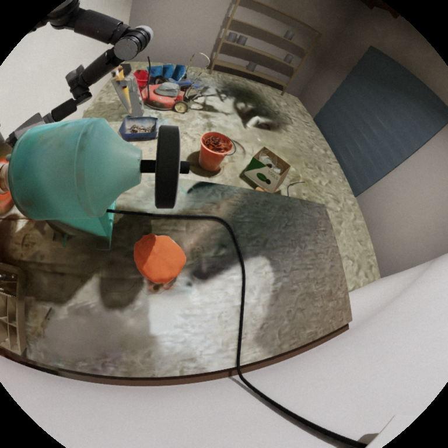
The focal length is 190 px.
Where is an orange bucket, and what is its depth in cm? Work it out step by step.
Location: (212, 160)
Edges: (198, 161), (227, 136)
Span in the image = sqrt((227 - 198)^2 + (161 - 136)^2) = 38 px
Physical span: about 36.1 cm
Depth = focal length * physical span / span in the image = 190 * 36.1 / 38 = 180.5 cm
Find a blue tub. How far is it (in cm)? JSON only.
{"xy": [124, 126], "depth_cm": 163.5}
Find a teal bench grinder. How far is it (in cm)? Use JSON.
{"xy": [94, 168], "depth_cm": 21.4}
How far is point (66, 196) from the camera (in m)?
0.20
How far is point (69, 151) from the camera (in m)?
0.18
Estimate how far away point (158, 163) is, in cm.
24.5
